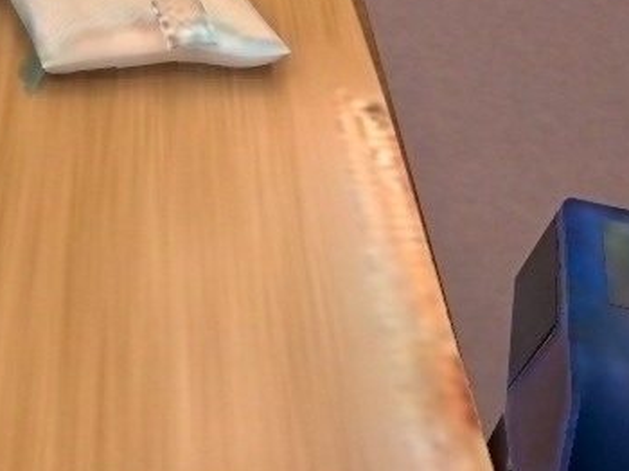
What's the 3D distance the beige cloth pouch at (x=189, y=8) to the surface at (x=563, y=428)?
about 18.6 cm
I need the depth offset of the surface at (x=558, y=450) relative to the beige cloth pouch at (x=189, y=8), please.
about -13.3 cm
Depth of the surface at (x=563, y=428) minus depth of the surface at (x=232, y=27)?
about -13.8 cm
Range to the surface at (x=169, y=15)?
about 30.5 cm
